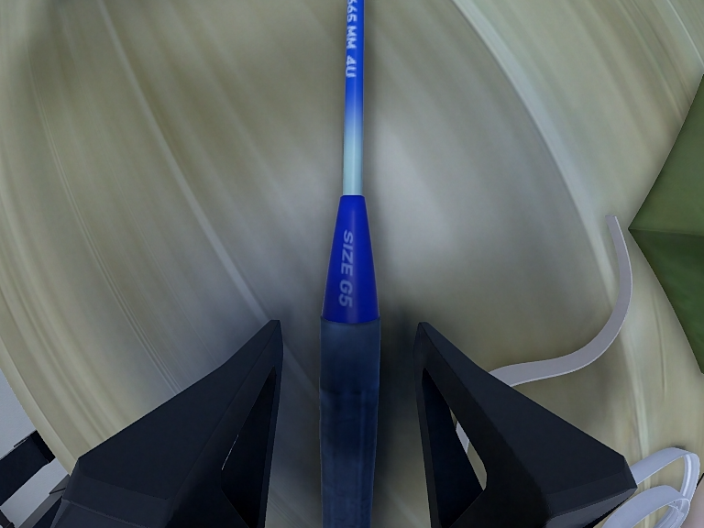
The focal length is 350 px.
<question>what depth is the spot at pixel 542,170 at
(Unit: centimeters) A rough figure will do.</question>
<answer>14</answer>
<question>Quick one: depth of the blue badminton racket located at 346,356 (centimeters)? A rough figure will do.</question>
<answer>12</answer>
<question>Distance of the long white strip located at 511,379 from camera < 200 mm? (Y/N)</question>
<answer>Y</answer>
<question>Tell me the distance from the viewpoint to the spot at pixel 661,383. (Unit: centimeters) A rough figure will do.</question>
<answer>15</answer>
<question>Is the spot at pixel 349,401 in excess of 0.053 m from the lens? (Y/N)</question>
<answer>Y</answer>
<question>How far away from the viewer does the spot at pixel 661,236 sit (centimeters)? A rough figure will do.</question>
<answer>12</answer>
